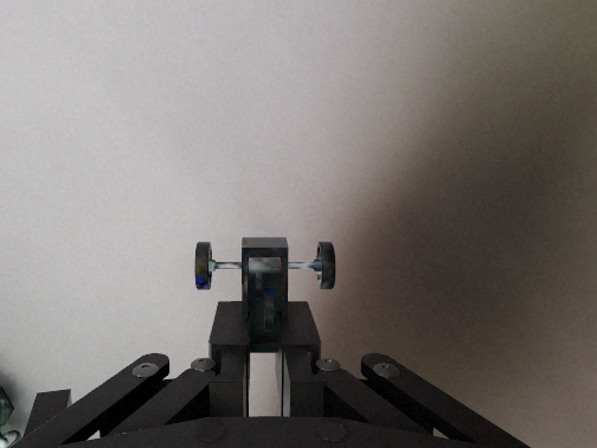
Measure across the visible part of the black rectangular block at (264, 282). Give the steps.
Physical size ≈ 2.5 cm
Opposite edges: (264, 237), (264, 352)
Apparent size = 352 - 237 = 115 px
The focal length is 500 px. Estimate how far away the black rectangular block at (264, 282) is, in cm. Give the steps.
Distance from the camera = focal length * physical size / apparent size = 500 * 2.5 / 115 = 10.9 cm
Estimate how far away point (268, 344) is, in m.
0.108
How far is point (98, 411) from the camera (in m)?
0.077
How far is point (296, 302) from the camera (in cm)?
11.5
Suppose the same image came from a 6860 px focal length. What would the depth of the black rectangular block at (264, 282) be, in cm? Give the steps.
Distance from the camera = focal length * physical size / apparent size = 6860 * 2.5 / 115 = 149.1 cm
